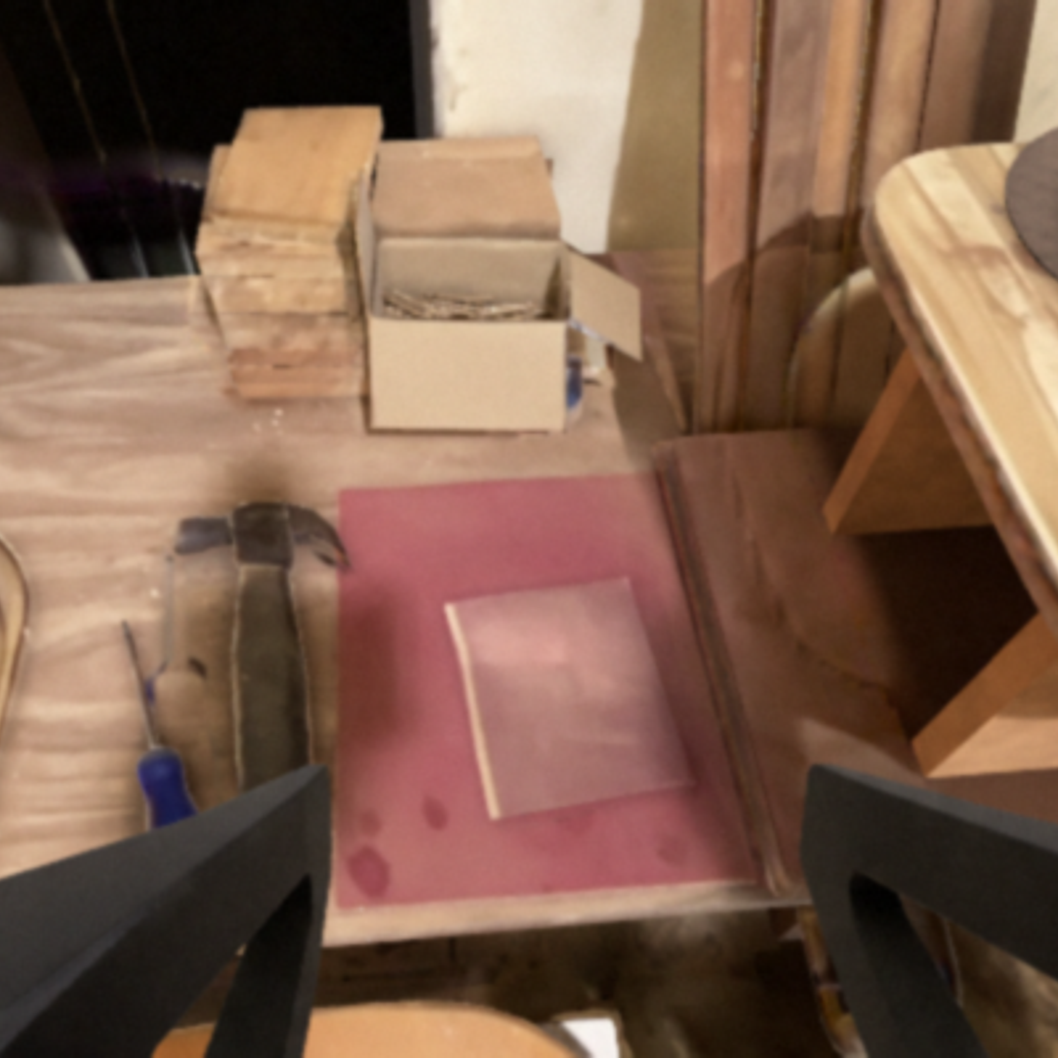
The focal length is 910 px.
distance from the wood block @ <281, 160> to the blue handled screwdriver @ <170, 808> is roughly forty-two centimetres
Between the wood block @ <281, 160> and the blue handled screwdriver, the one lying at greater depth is the wood block.
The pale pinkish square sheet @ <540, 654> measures eleven centimetres across.
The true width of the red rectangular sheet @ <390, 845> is twenty-two centimetres.
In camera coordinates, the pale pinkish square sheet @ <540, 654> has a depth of fifty-five centimetres.
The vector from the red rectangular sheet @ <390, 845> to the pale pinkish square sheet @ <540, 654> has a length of fourteen centimetres.
